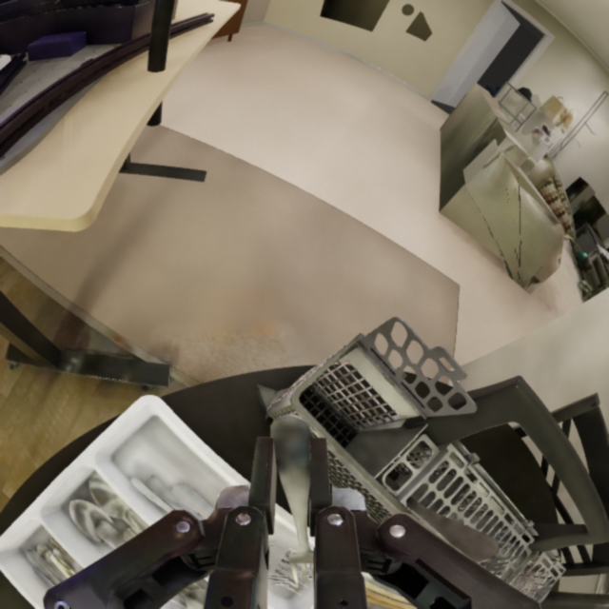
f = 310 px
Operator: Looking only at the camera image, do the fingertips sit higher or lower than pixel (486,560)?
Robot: In the camera image, the fingertips appear higher than pixel (486,560).
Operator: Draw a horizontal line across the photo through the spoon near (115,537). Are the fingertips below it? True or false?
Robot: False.
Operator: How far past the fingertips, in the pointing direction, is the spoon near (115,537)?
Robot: Looks like 3.3 cm.
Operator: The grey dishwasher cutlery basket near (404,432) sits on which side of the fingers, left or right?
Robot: For the grey dishwasher cutlery basket near (404,432), it's right.
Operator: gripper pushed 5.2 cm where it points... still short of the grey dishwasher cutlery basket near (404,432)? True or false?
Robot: true
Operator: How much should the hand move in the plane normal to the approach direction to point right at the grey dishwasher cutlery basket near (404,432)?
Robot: The sideways and vertical offset from the gripper's axis to the grey dishwasher cutlery basket near (404,432) is 9.5 cm right and 8.6 cm down.
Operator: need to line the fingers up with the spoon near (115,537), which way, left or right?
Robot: left
